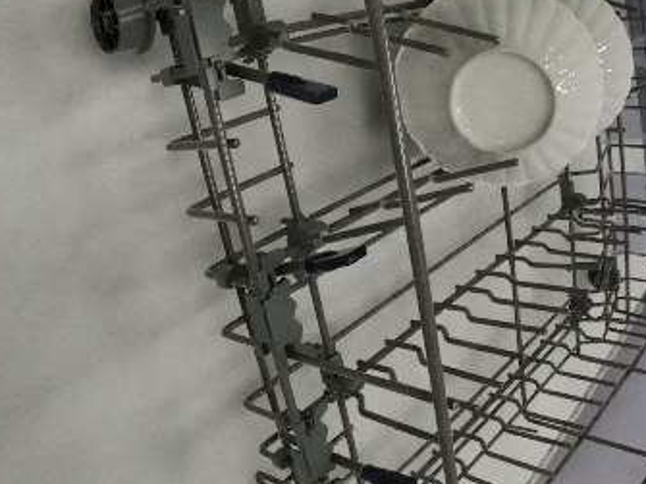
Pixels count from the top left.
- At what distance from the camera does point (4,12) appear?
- 0.238 meters
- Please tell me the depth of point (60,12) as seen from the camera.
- 0.256 meters
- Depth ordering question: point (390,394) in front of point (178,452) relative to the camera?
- no
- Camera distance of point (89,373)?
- 0.284 meters
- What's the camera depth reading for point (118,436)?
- 0.297 meters
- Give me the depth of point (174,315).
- 0.316 meters
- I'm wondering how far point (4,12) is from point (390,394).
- 0.343 meters
